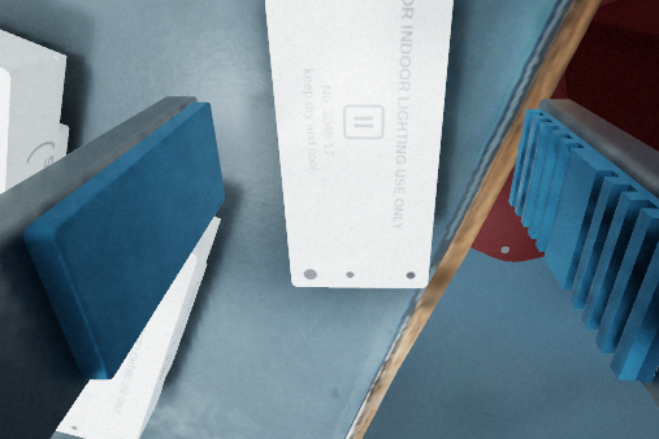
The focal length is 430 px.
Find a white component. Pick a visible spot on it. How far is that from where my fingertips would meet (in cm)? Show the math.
Where the fingertips would meet: at (366, 153), depth ~ 8.7 cm
White component: at (359, 216), depth ~ 10.7 cm
Forward = object depth - fingertip depth = 10.7 - 8.7 = 2.0 cm
Right of the fingertips ~ -0.2 cm
Down from the fingertips ~ 1.4 cm
Total distance = sqrt(forward**2 + right**2 + down**2) = sqrt(2.0**2 + (-0.2)**2 + 1.4**2) = 2.4 cm
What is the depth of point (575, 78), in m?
0.470
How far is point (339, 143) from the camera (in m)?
0.098
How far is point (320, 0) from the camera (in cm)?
8.4
